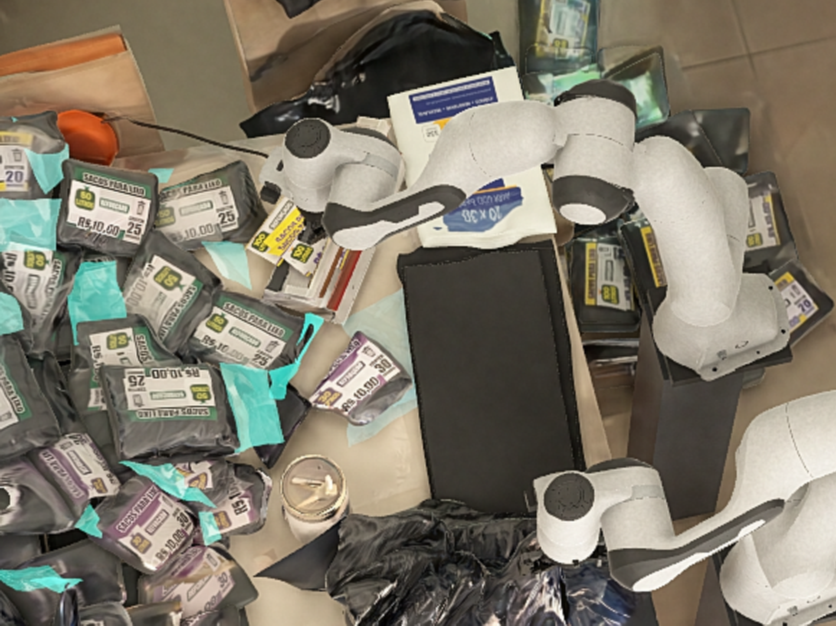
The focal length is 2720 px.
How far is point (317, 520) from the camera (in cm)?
413.3
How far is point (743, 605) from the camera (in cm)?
427.2
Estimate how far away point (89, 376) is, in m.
4.383
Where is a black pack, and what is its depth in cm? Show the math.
Location: (612, 292)
Edge pixels: (601, 237), (606, 332)
Size in the image = √((606 − 601)² + (332 − 237)²) = 95 px
True size ≈ 18.7 cm
Depth = focal length × true size ÷ size in the image = 2720 × 18.7 ÷ 95 = 535.4 cm
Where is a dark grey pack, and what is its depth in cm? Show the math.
Location: (266, 337)
Edge pixels: (211, 314), (300, 360)
Size in the image = √((300 − 211)² + (360 − 314)²) = 100 px
True size ≈ 16.5 cm
Depth = focal length × true size ÷ size in the image = 2720 × 16.5 ÷ 100 = 448.8 cm
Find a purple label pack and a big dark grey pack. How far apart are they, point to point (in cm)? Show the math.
Purple label pack: pixel (386, 383), depth ≈ 443.2 cm
Big dark grey pack: pixel (189, 396), depth ≈ 436.1 cm
Gap across the image ≈ 31.5 cm
Depth gap = 443.2 − 436.1 = 7.1 cm
Distance = √(gap across the image² + depth gap²) = √(31.5² + 7.1²) = 32.3 cm
